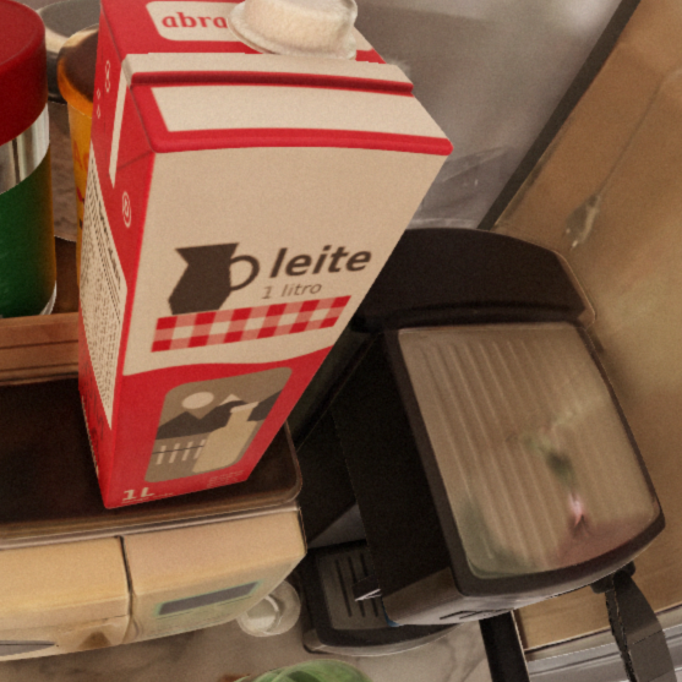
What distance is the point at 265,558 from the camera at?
That's 276 millimeters.

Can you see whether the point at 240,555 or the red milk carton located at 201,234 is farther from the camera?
That would be the point at 240,555.

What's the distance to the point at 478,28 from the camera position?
Its depth is about 493 millimeters.

